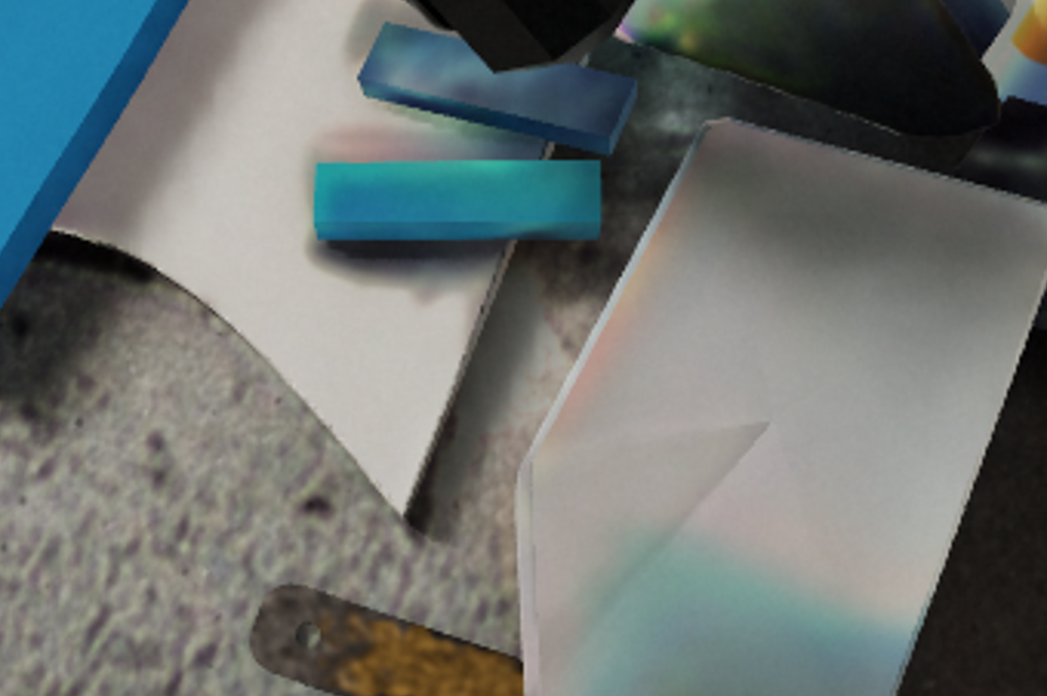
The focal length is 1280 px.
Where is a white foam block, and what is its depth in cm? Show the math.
Pixel: (805, 343)
Edge pixels: (567, 380), (957, 523)
Span in the image = √((957 - 567)² + (523 - 380)²) = 415 px
Physical span ≈ 8.2 cm
Depth = focal length · physical span / span in the image = 1280 · 8.2 / 415 = 25.3 cm
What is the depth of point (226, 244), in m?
0.350
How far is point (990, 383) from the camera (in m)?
0.260
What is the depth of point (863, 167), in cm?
27.6
